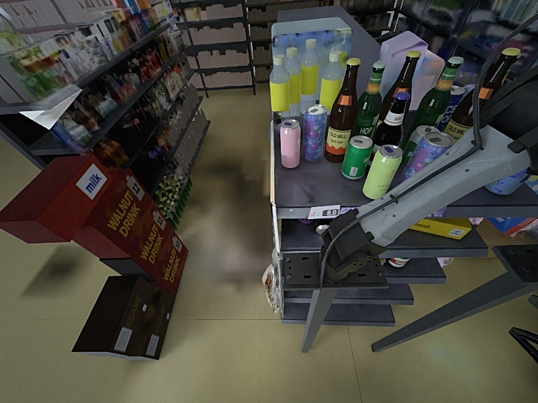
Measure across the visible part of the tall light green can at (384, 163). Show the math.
Actual size ≈ 14.6 cm
Edge pixels: (368, 197), (394, 145)
Apparent size = √((394 − 368)² + (197 − 145)²) = 58 px
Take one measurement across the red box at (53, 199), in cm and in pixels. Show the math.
Actual size ≈ 30.3 cm
Edge pixels: (33, 179), (81, 226)
Apparent size = √((81 − 33)² + (226 − 179)²) = 67 px
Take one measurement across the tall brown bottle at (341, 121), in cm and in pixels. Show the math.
Actual size ≈ 28.0 cm
Edge pixels: (331, 162), (357, 58)
Apparent size = √((357 − 331)² + (162 − 58)²) = 107 px
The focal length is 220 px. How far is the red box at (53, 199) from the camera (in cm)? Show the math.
Distance = focal length × actual size / apparent size = 220 × 30.3 / 67 = 99.5 cm
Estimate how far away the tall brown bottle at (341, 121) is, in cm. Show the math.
Distance = focal length × actual size / apparent size = 220 × 28.0 / 107 = 57.6 cm
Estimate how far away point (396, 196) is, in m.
0.310
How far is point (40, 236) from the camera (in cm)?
92.9
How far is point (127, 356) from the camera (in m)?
1.307
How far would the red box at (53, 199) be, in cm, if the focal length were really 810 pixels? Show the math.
Distance = focal length × actual size / apparent size = 810 × 30.3 / 67 = 366.3 cm
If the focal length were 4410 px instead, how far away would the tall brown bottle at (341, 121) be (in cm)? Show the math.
Distance = focal length × actual size / apparent size = 4410 × 28.0 / 107 = 1154.0 cm
